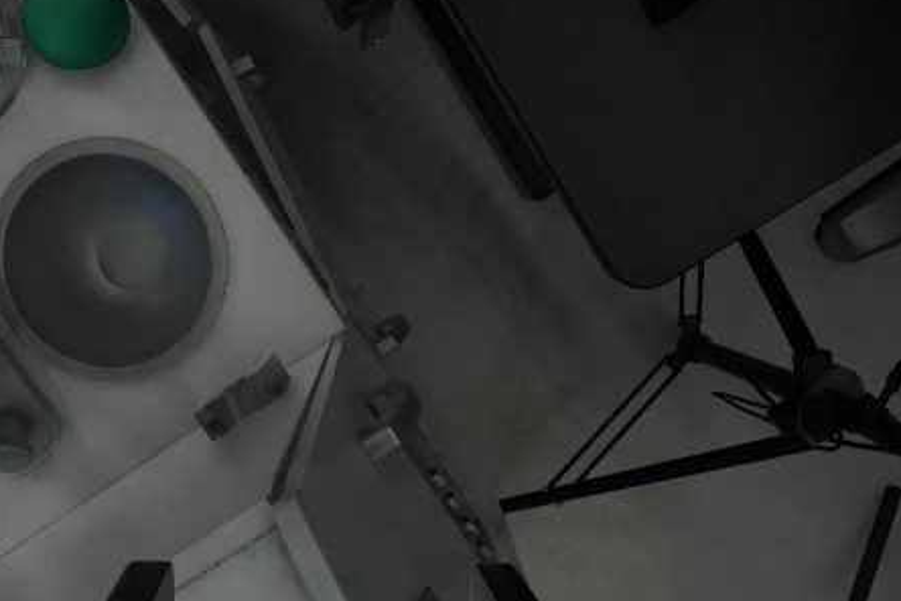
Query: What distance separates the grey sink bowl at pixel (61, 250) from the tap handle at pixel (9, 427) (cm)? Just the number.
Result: 14.3
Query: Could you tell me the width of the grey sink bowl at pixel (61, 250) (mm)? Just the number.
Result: 166
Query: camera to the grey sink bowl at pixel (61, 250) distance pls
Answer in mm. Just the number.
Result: 749
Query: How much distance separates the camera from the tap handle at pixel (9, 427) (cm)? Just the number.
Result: 68.6
